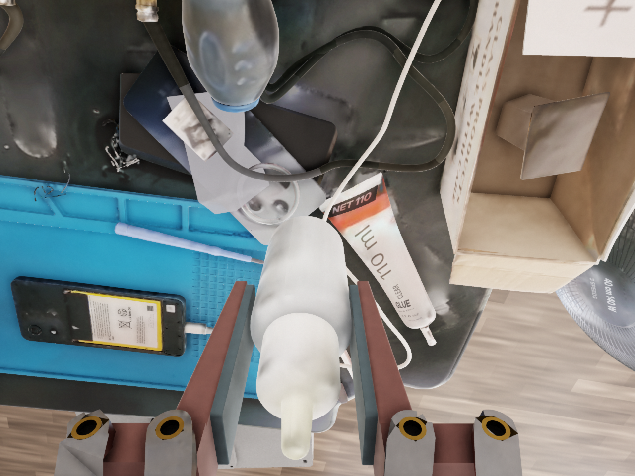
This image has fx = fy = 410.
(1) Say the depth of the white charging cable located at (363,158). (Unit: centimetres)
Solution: Around 32.5 centimetres.
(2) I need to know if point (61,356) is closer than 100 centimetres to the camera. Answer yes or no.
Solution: yes
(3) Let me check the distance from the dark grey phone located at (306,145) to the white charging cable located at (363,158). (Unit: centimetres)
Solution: Estimated: 4.9 centimetres.
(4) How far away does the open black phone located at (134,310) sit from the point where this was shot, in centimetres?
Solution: That's 41.5 centimetres.
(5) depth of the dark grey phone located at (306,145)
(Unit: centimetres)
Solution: Around 33.8 centimetres.
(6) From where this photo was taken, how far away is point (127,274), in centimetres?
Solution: 40.6 centimetres, roughly.
